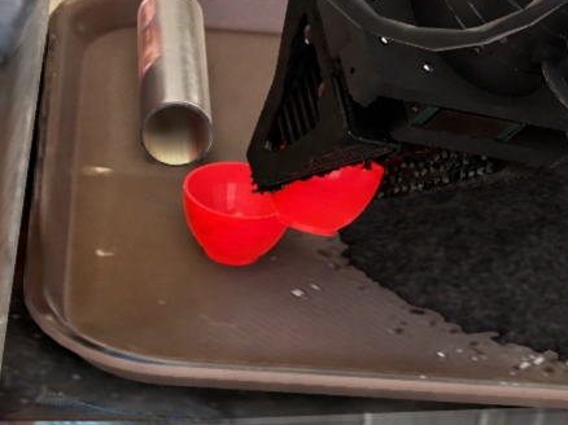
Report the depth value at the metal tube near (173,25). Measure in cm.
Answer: 92.4 centimetres.
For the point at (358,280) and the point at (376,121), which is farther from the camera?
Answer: The point at (358,280).
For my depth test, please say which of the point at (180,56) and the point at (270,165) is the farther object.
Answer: The point at (180,56).
